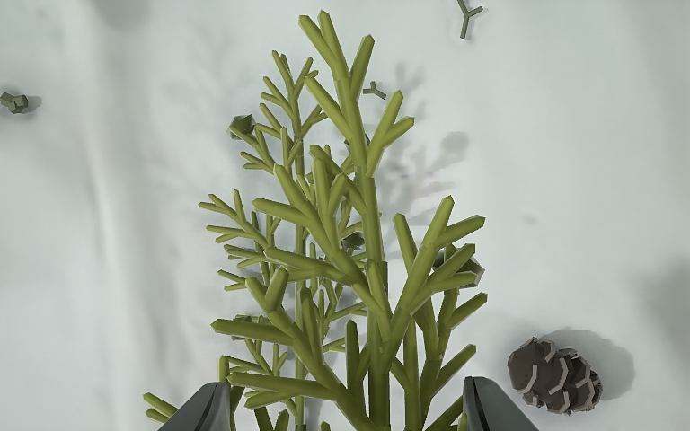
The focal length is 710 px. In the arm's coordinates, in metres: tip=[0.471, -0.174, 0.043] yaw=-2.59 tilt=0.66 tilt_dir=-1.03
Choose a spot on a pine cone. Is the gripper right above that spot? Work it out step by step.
Pine cone: at (543, 366)
Where the gripper would land: (352, 373)
Offset right in the picture: about 0.049 m
Offset up in the picture: about 0.001 m
Picture right, in the arm's axes = (cos(yaw), sin(yaw)) = (cos(-2.59), sin(-2.59)) = (-0.852, -0.524)
Picture up, in the arm's axes = (-sin(yaw), cos(yaw)) = (0.524, -0.852)
Move = offset right * picture right + offset up * picture up = 0.049 * (-0.852, -0.524) + 0.001 * (0.524, -0.852) = (-0.041, -0.027) m
New position = tip + move = (0.471, -0.174) + (-0.041, -0.027) = (0.430, -0.201) m
Length of the move = sqrt((-0.041)^2 + (-0.027)^2) = 0.049 m
Lined up (within 0.02 m)? 0.049 >= 0.02, so no
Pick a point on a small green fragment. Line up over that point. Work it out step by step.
Small green fragment: at (14, 105)
Where the gripper would land: (352, 373)
Offset right in the picture: about -0.096 m
Offset up in the picture: about 0.078 m
Picture right, in the arm's axes = (cos(yaw), sin(yaw)) = (cos(-2.59), sin(-2.59)) = (-0.852, -0.524)
Picture up, in the arm's axes = (-sin(yaw), cos(yaw)) = (0.524, -0.852)
Move = offset right * picture right + offset up * picture up = -0.096 * (-0.852, -0.524) + 0.078 * (0.524, -0.852) = (0.123, -0.016) m
New position = tip + move = (0.471, -0.174) + (0.123, -0.016) = (0.594, -0.190) m
Length of the move = sqrt(0.123^2 + (-0.016)^2) = 0.124 m
Lined up to begin with (within 0.02 m)? 0.124 >= 0.02, so no
